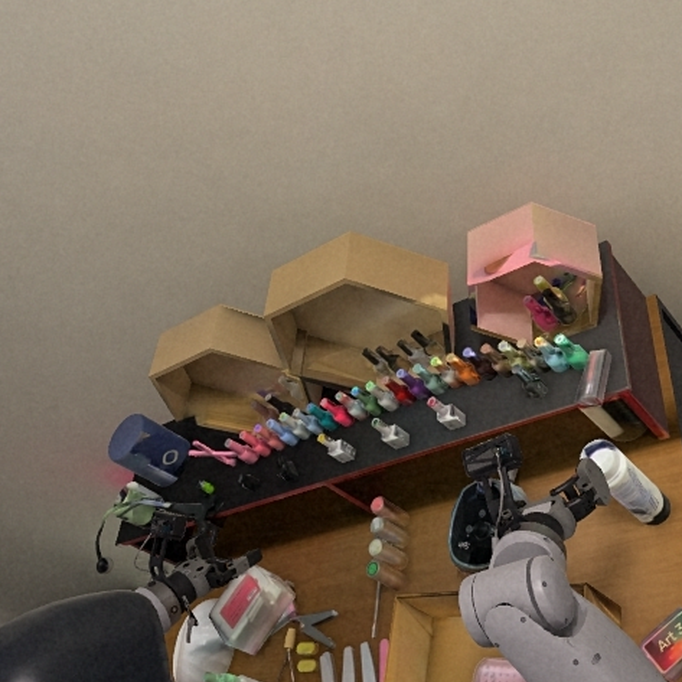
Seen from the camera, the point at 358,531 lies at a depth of 161 cm.
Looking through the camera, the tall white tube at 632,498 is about 116 cm away.
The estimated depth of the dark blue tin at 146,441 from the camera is 175 cm.
